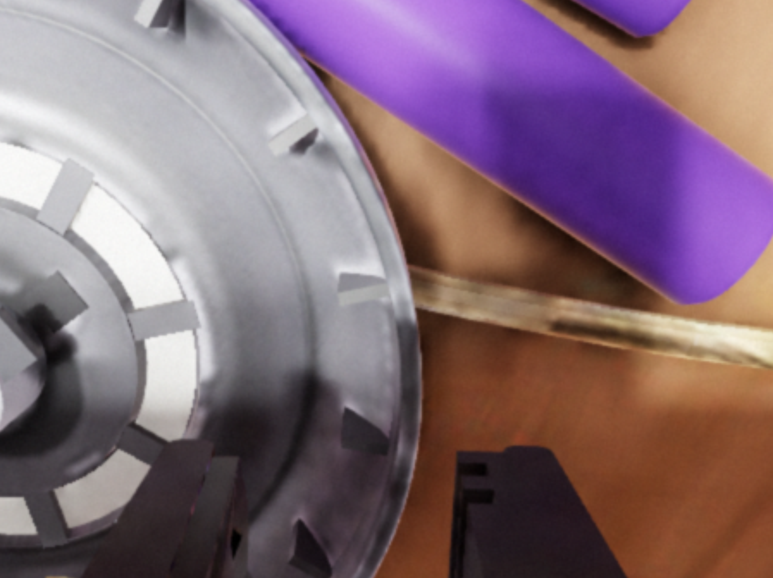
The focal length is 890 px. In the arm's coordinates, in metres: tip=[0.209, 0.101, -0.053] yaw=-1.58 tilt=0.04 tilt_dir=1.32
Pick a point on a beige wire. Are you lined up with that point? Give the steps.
Beige wire: pixel (729, 338)
Where the gripper would land: (371, 373)
Error right in the picture: about 0.042 m
Error up in the picture: about 0.005 m
Picture right, in the arm's axes = (cos(yaw), sin(yaw)) = (cos(-1.58), sin(-1.58)) = (-0.009, -1.000)
Picture up, in the arm's axes = (-sin(yaw), cos(yaw)) = (1.000, -0.009)
Move = error right * picture right + error up * picture up = 0.042 * (-0.009, -1.000) + 0.005 * (1.000, -0.009) = (0.005, -0.042) m
New position = tip + move = (0.209, 0.101) + (0.005, -0.042) = (0.214, 0.059) m
Length of the move = sqrt(0.005^2 + (-0.042)^2) = 0.042 m
Lined up (within 0.02 m)? 0.042 >= 0.02, so no
